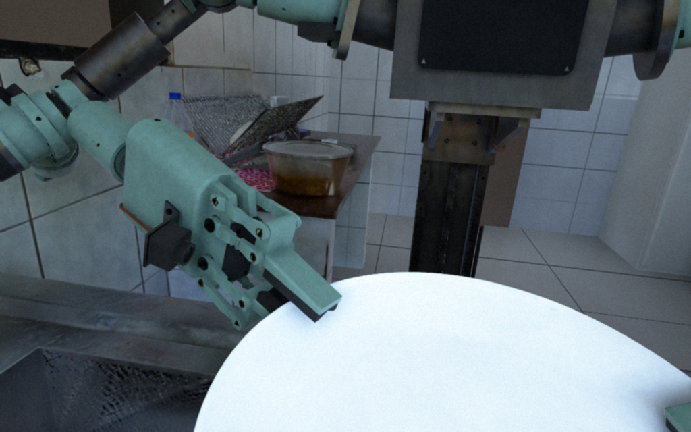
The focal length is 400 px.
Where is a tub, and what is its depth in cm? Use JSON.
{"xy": [296, 179], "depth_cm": 115.3}
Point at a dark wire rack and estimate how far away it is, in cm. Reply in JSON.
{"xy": [289, 120], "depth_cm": 162.5}
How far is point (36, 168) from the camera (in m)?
0.47
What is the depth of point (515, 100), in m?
0.55
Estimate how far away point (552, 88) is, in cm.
53.8
